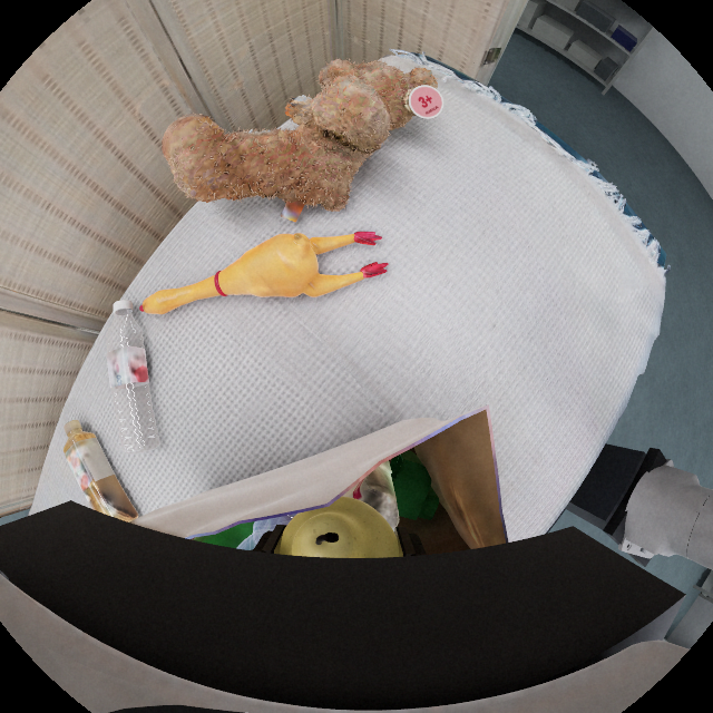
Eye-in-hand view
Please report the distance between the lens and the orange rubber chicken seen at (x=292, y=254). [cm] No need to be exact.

31

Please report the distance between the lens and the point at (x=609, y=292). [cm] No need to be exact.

37

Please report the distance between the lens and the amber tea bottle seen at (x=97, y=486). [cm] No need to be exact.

29

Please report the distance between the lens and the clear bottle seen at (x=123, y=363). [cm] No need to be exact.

31

